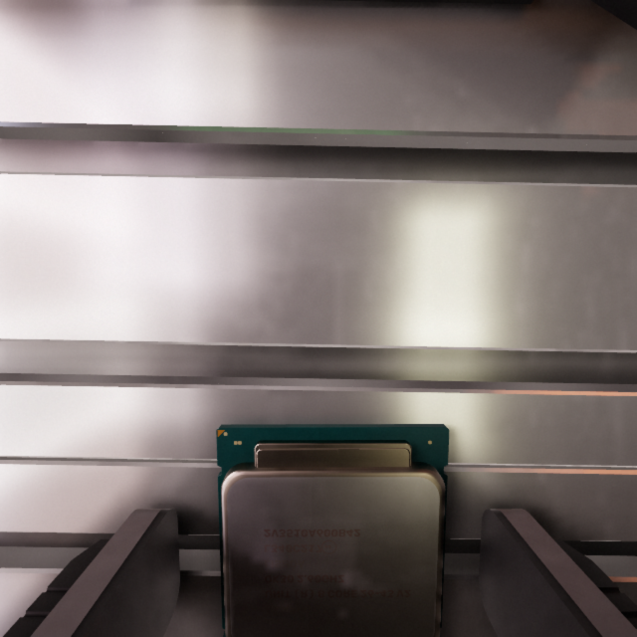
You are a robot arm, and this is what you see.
I want to know how far the point at 167,434 is from the camera. (Unit: inches) No need to be exact. Return JSON.
Answer: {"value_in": 3}
Say how far the point at 279,272 is from the point at 247,373. (Unit: inches) No need to be exact. Return JSON.
Answer: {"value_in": 1}
Give the depth of the point at 274,555 relative to the camera. (Unit: inches) No need to be exact. Return JSON.
Answer: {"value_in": 3}
Is the camera more than 1 inch away from the point at 279,272? Return JSON.
Answer: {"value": true}
If I'm looking through this camera, how far away is the point at 64,449 (inches)? No need to be exact. Return JSON.
Answer: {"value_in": 3}
Can you tell how far the point at 247,373 is from the camera (inches)? No need to be exact. Return JSON.
Answer: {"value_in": 3}
I need to know if the point at 236,480 is closer than 1 inch to the camera. Return JSON.
Answer: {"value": false}
